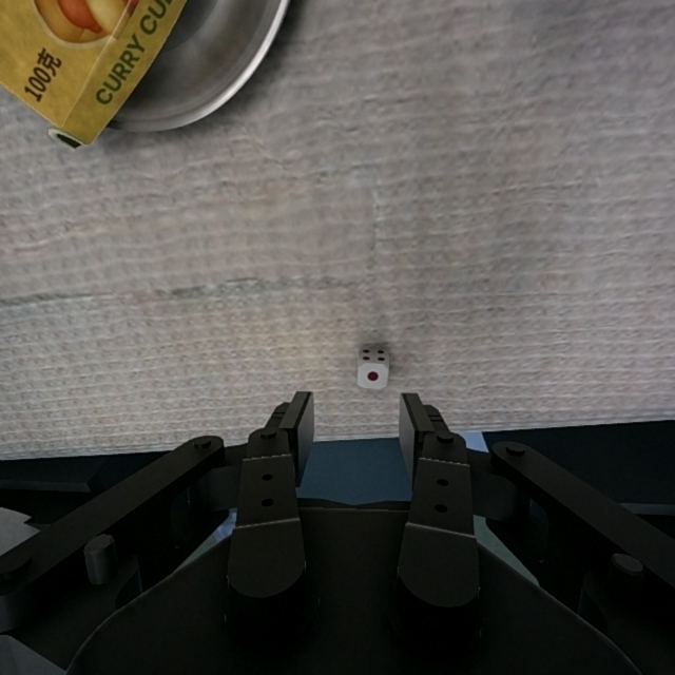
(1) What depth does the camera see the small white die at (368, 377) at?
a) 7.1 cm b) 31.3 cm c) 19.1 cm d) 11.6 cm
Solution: c
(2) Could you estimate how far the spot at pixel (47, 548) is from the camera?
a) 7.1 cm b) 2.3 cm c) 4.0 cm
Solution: a
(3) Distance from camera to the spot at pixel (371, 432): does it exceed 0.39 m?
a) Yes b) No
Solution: b
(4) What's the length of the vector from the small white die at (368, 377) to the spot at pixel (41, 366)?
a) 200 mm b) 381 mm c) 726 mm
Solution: a
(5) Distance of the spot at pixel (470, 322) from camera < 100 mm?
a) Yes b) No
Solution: b
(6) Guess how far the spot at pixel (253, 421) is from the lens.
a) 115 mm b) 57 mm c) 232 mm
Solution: c
